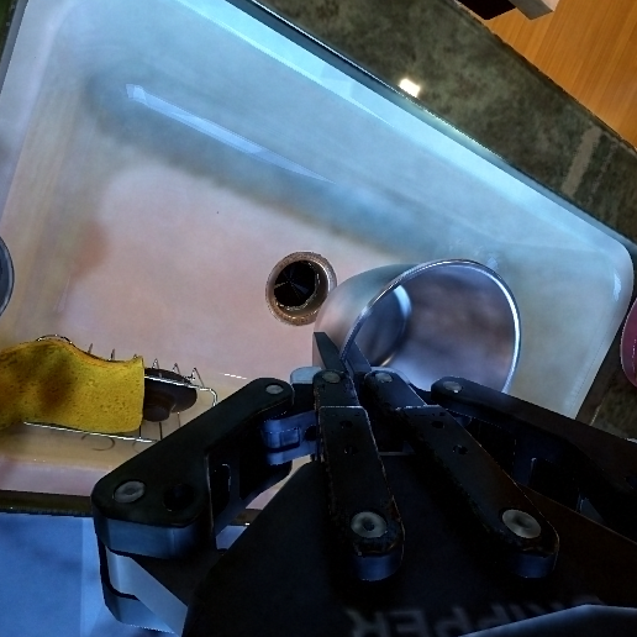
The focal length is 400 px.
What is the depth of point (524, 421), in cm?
10.2
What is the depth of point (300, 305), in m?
0.647
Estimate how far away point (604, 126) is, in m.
0.417
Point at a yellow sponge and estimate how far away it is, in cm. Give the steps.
Pixel: (21, 379)
Opposite edges: (65, 425), (68, 343)
Apparent size = sqrt((68 - 65)^2 + (425 - 343)^2) = 82 px
Actual size ≈ 7.6 cm
Depth = focal length * actual size / apparent size = 400 * 7.6 / 82 = 37.1 cm
